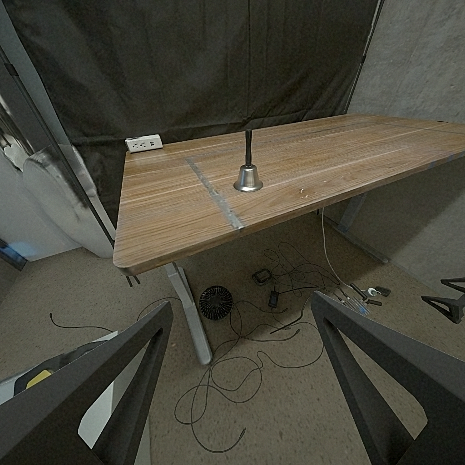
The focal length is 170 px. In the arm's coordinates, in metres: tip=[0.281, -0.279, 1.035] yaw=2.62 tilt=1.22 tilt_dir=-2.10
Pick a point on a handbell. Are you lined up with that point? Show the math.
Handbell: at (250, 180)
Going straight down, the gripper lands at: (245, 402)
Offset right in the image ≈ 0.038 m
Offset up in the image ≈ 0.335 m
Image right, in the arm's axes = (cos(yaw), sin(yaw)) = (cos(2.62), sin(2.62)) = (-0.867, 0.498)
Image up, in the arm's axes = (-sin(yaw), cos(yaw)) = (-0.498, -0.867)
Move = offset right * image right + offset up * image up = 0.038 * (-0.867, 0.498) + 0.335 * (-0.498, -0.867) = (-0.200, -0.272) m
Target = tip + move = (0.281, -0.279) + (-0.200, -0.272) = (0.081, -0.551) m
Length of the move = sqrt((-0.200)^2 + (-0.272)^2) = 0.338 m
Lined up (within 0.02 m)? 0.338 >= 0.02, so no
